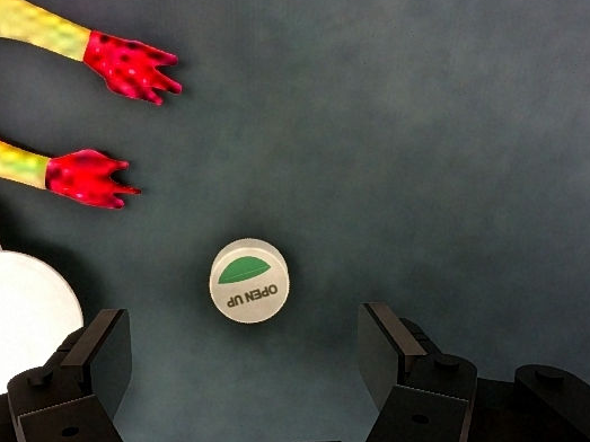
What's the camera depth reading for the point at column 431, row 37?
~20 centimetres
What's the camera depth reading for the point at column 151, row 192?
~20 centimetres
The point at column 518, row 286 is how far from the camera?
~22 centimetres
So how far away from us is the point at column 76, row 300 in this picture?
~18 centimetres
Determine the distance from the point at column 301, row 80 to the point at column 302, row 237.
~6 centimetres
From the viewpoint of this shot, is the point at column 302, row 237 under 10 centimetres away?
no
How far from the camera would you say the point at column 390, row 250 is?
~21 centimetres
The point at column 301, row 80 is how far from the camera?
~20 centimetres
